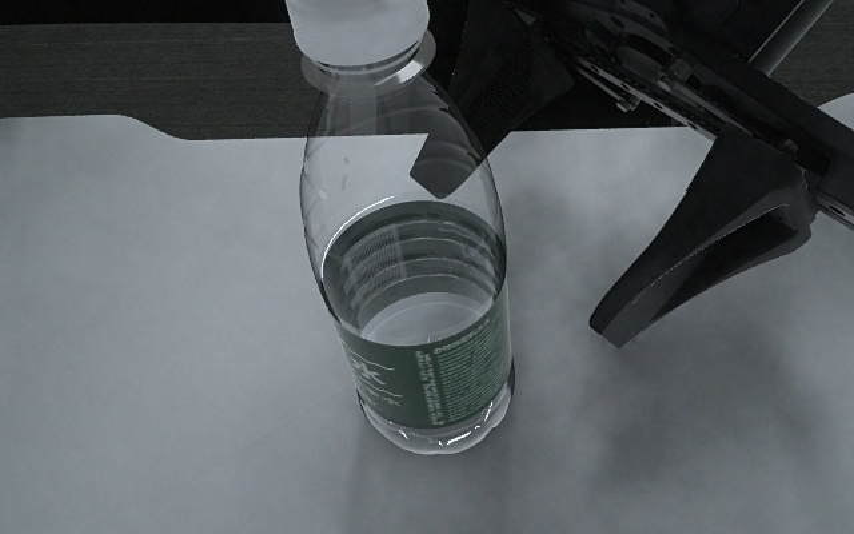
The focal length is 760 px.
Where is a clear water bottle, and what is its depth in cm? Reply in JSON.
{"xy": [402, 200], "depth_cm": 18.8}
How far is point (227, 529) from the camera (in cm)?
27.8
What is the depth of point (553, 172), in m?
0.376
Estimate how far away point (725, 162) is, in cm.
21.8
